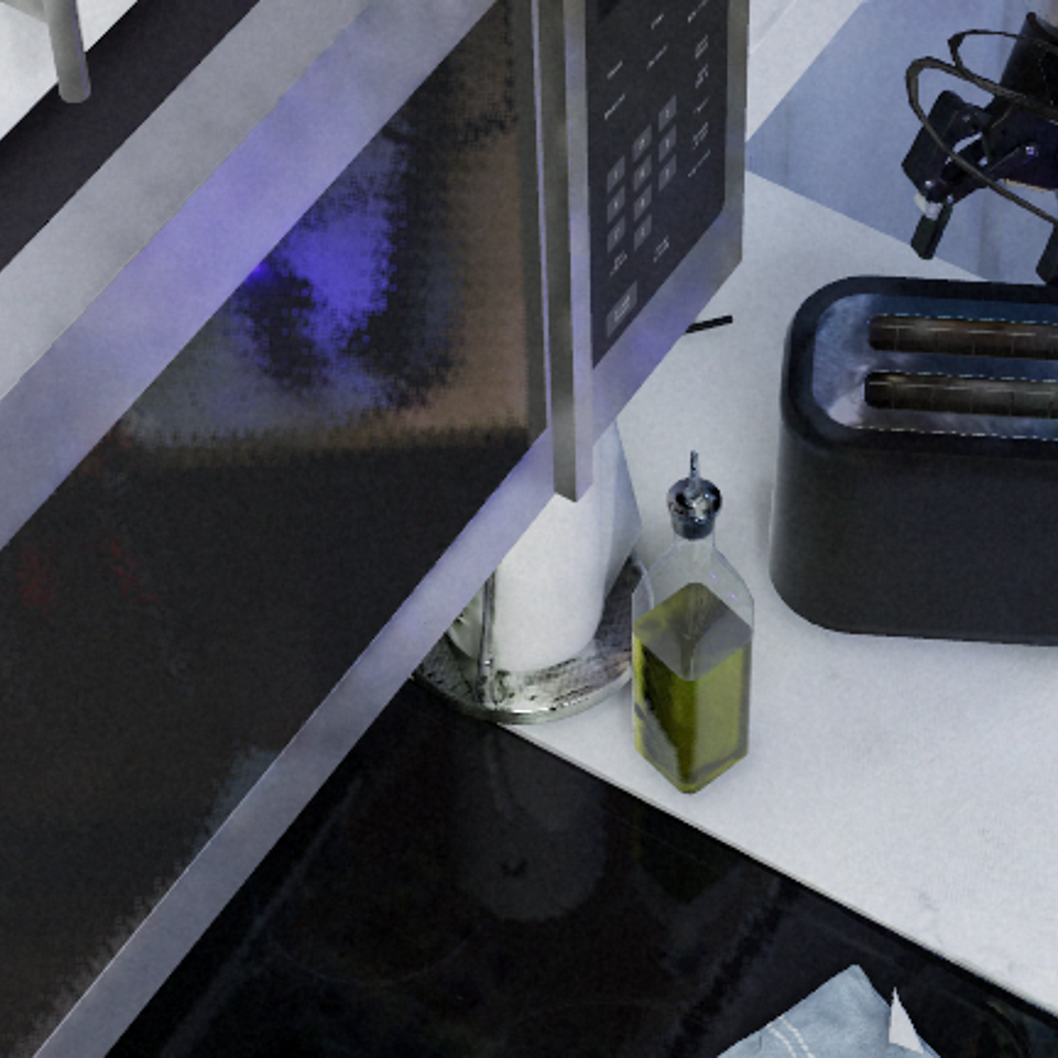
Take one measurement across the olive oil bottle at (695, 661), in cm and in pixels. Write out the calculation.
Physical span ≈ 7.2 cm
Endpoints: (632, 661), (751, 661)
Span in pixels = 751 − 632 = 119 px
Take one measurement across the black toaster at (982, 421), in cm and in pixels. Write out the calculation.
Physical span ≈ 23.1 cm
Endpoints: (968, 641), (991, 281)
Span in pixels = √((991 − 968)² + (641 − 281)²) = 361 px
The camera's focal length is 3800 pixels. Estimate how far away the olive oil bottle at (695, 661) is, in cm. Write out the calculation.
Depth = focal length × physical span / span in pixels = 3800 × 7.2 / 119 = 229.9 cm
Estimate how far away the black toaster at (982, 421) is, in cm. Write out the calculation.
Depth = focal length × physical span / span in pixels = 3800 × 23.1 / 361 = 243.2 cm
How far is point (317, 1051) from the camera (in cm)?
226.1
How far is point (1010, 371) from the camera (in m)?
2.32
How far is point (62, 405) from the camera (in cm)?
134.5
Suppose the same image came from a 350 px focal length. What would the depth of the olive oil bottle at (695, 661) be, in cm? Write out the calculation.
Depth = focal length × physical span / span in pixels = 350 × 7.2 / 119 = 21.2 cm
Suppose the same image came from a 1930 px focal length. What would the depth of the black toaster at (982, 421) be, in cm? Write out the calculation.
Depth = focal length × physical span / span in pixels = 1930 × 23.1 / 361 = 123.5 cm
